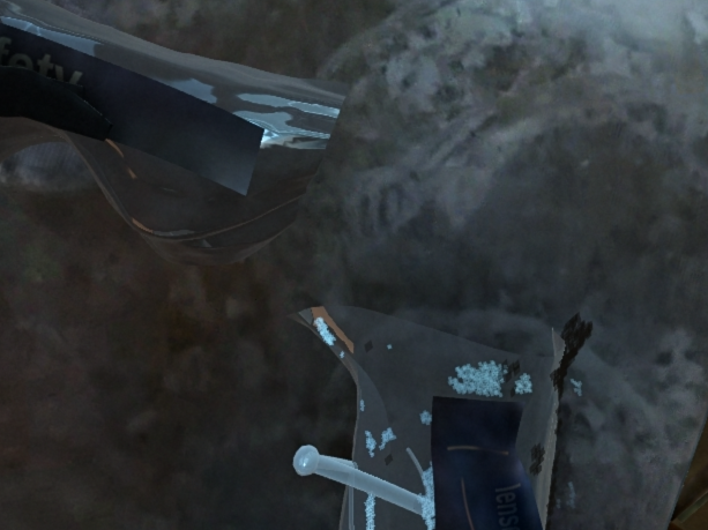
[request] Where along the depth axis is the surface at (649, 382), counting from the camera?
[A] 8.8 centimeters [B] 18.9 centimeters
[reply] B
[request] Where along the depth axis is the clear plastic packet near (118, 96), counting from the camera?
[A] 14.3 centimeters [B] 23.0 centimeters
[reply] A
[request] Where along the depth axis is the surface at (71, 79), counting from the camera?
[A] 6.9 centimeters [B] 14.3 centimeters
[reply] B
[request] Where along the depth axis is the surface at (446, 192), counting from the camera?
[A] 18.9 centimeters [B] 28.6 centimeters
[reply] A
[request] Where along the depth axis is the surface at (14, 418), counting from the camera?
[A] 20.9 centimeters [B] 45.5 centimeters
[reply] A
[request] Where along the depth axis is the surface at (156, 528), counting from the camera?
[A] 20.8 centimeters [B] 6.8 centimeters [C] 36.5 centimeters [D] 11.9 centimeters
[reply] A
